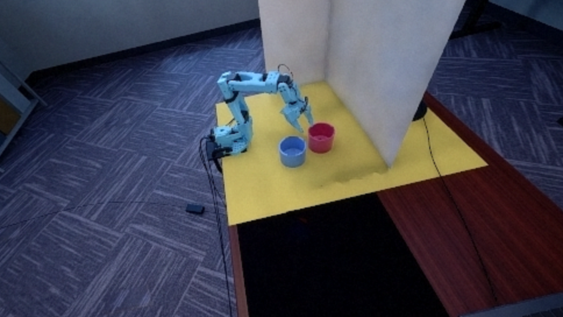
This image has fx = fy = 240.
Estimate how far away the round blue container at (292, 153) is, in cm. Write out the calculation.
True size ≈ 9.8 cm
Endpoints: (292, 136), (292, 167)
Apparent size = 167 - 136 = 31 px
Depth = focal length * true size / apparent size = 240 * 9.8 / 31 = 75.9 cm
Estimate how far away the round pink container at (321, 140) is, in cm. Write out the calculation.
True size ≈ 10.0 cm
Endpoints: (321, 122), (321, 153)
Apparent size = 153 - 122 = 31 px
Depth = focal length * true size / apparent size = 240 * 10.0 / 31 = 77.4 cm
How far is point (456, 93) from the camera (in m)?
1.859
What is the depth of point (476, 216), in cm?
55.3
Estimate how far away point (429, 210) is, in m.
0.578
